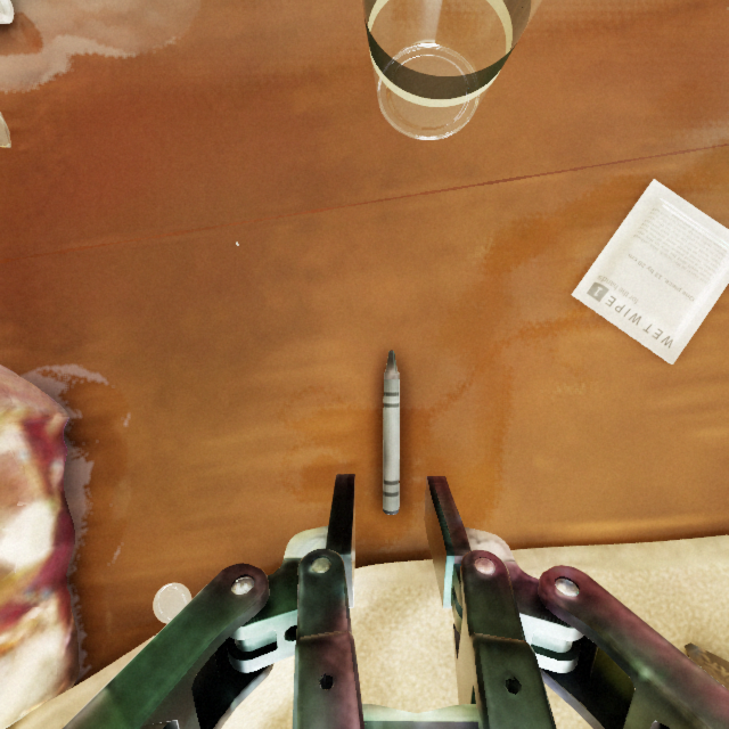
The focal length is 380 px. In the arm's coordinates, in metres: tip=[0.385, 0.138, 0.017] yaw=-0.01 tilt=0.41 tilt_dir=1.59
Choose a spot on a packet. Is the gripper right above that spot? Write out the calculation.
Packet: pixel (666, 256)
Spot straight below the gripper: (384, 474)
Gap right in the image ≈ 0.148 m
Gap up in the image ≈ 0.111 m
Image right, in the arm's axes = (cos(yaw), sin(yaw)) = (cos(-0.01), sin(-0.01)) = (1.000, -0.010)
Image up, in the arm's axes = (-sin(yaw), cos(yaw)) = (0.010, 1.000)
Move = gap right × image right + gap up × image up = 0.148 × (1.000, -0.010) + 0.111 × (0.010, 1.000) = (0.149, 0.110) m
Goal = tip + move = (0.385, 0.138) + (0.149, 0.110) = (0.534, 0.248) m
Length of the move = √(0.149² + 0.110²) = 0.185 m
Lined up (within 0.02 m)? 0.185 ≥ 0.02, so no
